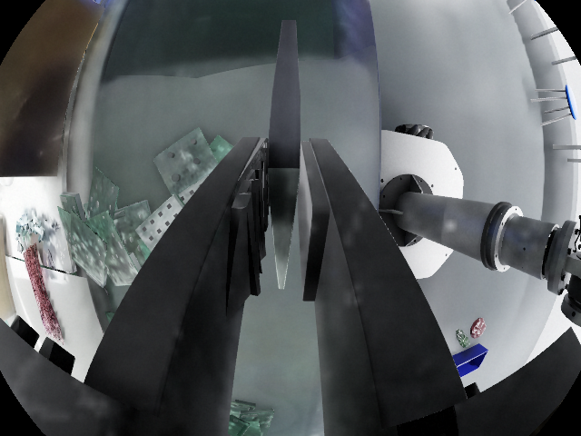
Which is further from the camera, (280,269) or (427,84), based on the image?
(427,84)

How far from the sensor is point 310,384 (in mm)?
269

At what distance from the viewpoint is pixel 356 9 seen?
7.54 inches

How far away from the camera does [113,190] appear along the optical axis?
0.164 metres

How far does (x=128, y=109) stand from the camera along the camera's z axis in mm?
187

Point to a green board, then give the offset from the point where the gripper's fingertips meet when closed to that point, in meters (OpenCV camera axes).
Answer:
(93, 258), offset (-0.198, 0.057, 0.083)

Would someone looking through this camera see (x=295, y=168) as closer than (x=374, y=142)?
Yes

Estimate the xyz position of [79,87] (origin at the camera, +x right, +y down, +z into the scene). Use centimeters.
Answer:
(-27.9, -17.2, 16.8)

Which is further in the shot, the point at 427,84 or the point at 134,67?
the point at 427,84

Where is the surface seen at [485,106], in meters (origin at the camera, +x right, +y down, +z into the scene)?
(1.308, -0.747, 0.984)

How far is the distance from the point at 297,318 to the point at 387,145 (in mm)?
619

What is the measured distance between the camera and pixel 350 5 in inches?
7.48

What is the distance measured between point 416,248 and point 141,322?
86.0 centimetres

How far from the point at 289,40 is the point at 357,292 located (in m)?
0.109

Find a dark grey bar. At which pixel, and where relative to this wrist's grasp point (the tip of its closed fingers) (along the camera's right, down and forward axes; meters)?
[283,214], offset (0.000, 0.015, -0.006)

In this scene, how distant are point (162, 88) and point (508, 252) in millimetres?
575

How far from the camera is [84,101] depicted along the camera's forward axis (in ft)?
0.571

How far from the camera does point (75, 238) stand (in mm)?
158

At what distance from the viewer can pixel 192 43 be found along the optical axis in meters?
0.183
